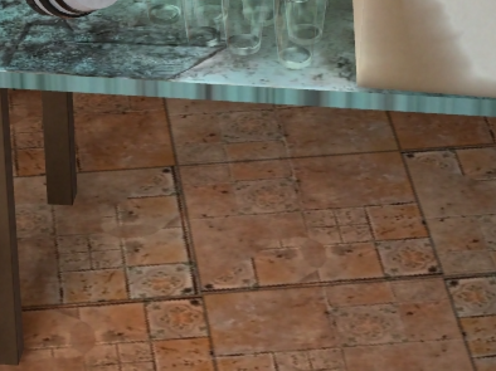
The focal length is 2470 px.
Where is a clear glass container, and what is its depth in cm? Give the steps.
Pixel: (243, 3)
Edge pixels: (222, 11), (264, 11)
Apparent size = 264 - 222 = 42 px
Physical size: about 5.6 cm
Depth = focal length * physical size / apparent size = 2470 * 5.6 / 42 = 329.3 cm
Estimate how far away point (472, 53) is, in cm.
320.3
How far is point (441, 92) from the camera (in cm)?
324.4
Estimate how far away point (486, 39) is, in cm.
318.8
